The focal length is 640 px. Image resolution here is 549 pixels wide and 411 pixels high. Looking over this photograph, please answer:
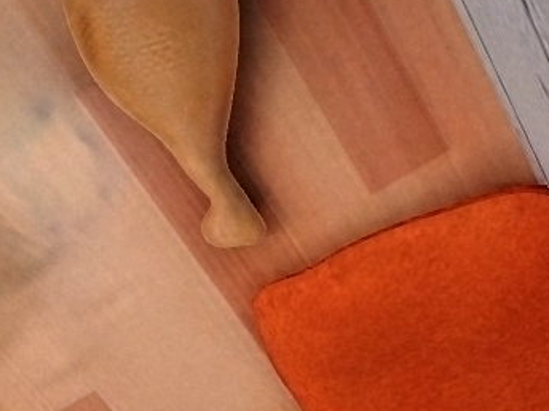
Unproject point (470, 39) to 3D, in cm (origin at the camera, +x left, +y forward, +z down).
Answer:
(-5.8, 19.1, -4.9)

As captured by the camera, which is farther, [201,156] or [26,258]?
[26,258]

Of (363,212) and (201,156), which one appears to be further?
(363,212)

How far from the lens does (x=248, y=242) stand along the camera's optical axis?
0.197 meters

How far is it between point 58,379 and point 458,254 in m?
0.146

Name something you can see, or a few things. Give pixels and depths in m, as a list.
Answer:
- orange cloth [409,348]: 0.212 m

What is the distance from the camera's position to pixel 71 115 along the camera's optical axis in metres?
0.206

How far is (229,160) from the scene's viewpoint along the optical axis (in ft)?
0.676

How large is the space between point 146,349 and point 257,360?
3.9cm

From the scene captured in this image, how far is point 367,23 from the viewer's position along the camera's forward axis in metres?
0.192

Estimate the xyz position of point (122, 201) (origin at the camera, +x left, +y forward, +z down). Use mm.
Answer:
(48, 212, -1)

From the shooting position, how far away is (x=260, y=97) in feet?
0.657

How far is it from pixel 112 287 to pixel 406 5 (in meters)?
0.130

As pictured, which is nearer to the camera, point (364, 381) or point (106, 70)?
point (106, 70)

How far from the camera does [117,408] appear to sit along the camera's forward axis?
234 mm

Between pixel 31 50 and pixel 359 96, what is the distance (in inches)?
3.83

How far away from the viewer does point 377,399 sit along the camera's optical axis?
0.218 metres

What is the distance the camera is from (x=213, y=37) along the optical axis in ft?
0.561
